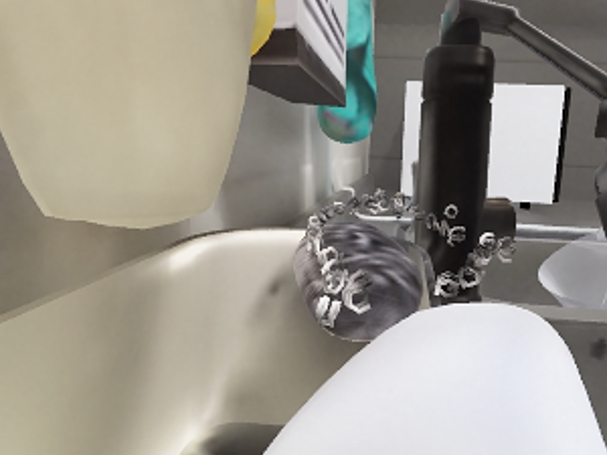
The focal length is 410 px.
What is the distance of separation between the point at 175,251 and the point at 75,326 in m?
0.045

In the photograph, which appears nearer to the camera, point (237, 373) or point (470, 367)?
point (470, 367)

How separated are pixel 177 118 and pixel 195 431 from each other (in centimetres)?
16.6

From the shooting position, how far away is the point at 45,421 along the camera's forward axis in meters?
0.109

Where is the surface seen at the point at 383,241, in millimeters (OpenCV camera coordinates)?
(27, 5, 134)

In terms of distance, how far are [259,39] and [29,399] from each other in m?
0.122

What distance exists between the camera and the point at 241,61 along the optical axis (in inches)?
2.54

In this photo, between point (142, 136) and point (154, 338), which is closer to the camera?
point (142, 136)

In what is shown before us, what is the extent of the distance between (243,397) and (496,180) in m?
0.839

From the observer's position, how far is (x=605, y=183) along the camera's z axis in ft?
0.588

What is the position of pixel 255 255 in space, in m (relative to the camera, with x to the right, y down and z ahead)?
(-0.018, 0.012, 0.184)

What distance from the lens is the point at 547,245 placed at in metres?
0.611

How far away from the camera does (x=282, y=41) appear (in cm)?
20.8

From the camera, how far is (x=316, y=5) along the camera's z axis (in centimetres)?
24.7

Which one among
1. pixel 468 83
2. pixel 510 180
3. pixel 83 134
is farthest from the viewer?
pixel 510 180

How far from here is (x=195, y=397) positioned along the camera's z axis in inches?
7.10

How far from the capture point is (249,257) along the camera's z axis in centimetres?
18.3
